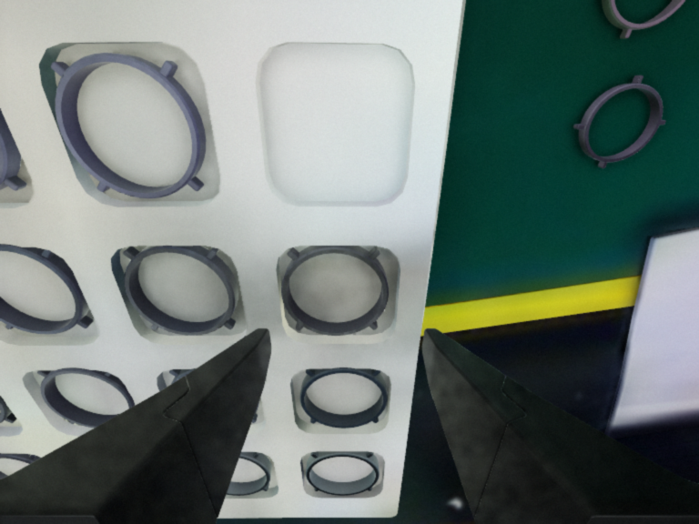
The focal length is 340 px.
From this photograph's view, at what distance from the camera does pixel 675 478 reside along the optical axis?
53mm

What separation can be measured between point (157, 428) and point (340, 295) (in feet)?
0.323

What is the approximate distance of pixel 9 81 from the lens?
10.9 cm

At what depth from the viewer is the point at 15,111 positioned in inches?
4.45

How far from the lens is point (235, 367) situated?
9.1cm

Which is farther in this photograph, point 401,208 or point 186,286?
point 186,286

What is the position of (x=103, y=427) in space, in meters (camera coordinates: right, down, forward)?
(-0.047, 0.032, 0.066)

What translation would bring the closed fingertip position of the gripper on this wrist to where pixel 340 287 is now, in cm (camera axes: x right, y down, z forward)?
(-0.3, -1.5, 3.2)

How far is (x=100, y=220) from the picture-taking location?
132 mm

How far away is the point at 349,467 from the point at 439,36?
23.6 cm

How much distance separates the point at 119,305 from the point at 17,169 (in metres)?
0.062

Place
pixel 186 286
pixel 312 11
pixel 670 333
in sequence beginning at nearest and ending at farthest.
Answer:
pixel 312 11, pixel 186 286, pixel 670 333

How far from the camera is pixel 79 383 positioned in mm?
185

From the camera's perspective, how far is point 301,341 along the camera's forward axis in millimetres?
163

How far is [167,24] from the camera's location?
0.333 ft

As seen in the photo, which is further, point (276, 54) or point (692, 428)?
point (692, 428)

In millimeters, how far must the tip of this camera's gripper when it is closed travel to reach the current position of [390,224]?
46

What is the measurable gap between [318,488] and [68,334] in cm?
17.0

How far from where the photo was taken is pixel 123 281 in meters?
0.150

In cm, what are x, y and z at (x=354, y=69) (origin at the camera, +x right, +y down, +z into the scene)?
(0.2, -6.3, 11.3)

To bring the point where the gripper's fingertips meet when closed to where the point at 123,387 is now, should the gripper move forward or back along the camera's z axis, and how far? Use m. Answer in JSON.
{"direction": "forward", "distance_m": 0.055}

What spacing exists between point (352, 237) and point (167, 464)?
0.093 metres

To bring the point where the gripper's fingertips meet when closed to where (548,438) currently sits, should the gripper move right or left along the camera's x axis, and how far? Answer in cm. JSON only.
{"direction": "right", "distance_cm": 3.7}

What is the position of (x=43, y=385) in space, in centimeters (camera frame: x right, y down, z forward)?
(-15.6, 6.3, 17.5)

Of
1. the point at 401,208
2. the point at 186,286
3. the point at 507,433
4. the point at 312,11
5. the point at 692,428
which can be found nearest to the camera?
the point at 507,433

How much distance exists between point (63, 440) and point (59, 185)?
0.163m

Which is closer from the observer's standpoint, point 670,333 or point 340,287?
point 340,287
